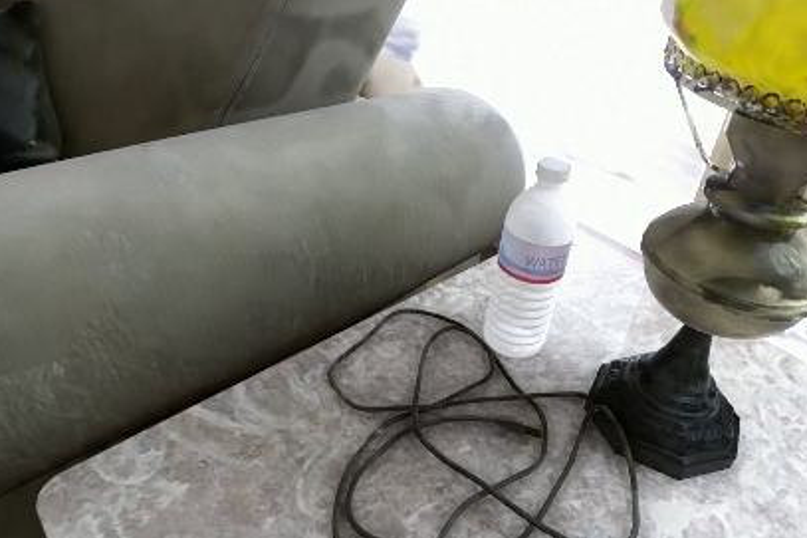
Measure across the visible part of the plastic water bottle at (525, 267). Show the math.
True size: about 6.0 cm
Edge pixels: (497, 261), (563, 275)
Size in the image = sqrt((563 - 497)^2 + (275 - 261)^2) = 67 px
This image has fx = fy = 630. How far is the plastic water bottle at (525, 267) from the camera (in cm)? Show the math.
Depth = focal length * true size / size in the image = 630 * 6.0 / 67 = 56.4 cm
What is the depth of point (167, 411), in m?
0.536
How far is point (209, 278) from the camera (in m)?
0.505
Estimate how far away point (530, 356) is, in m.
0.622
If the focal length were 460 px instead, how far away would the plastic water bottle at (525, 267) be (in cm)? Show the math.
Depth = focal length * true size / size in the image = 460 * 6.0 / 67 = 41.2 cm
